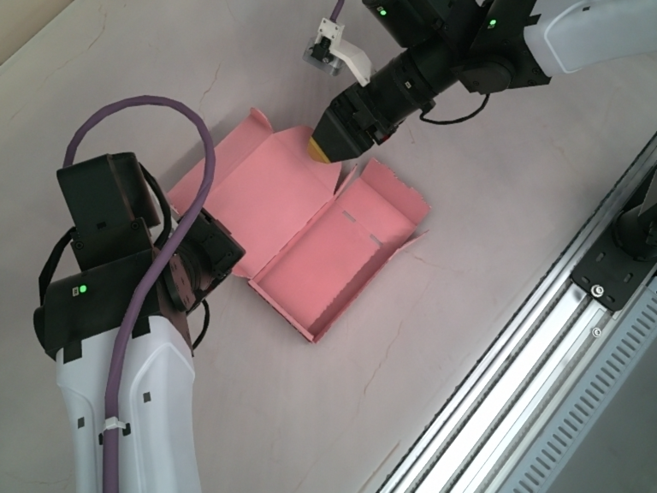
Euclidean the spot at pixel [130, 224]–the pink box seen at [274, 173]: 28.3 cm
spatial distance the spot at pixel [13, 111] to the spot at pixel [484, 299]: 65.4 cm
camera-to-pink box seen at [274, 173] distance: 63.1 cm
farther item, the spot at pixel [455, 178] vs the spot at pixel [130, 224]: The spot at pixel [455, 178]
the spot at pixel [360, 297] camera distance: 65.8 cm
